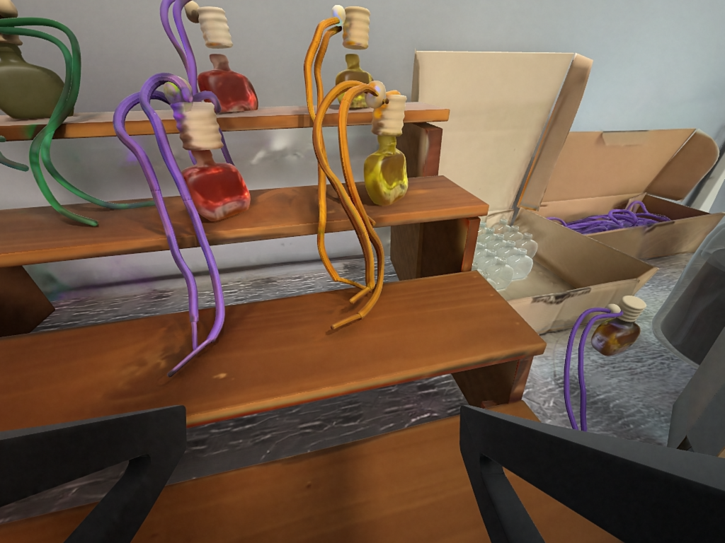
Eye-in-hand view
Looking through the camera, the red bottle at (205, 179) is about 16.2cm away.
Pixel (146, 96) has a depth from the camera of 13.7cm.
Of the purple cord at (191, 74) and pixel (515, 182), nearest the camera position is the purple cord at (191, 74).
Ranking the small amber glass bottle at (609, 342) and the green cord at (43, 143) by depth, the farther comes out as the small amber glass bottle.
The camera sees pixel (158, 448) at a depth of 7.5cm.
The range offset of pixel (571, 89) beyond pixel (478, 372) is 13.6cm.
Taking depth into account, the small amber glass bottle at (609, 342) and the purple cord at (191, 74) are 40.9cm apart.
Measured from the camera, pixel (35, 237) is 15.8cm away.
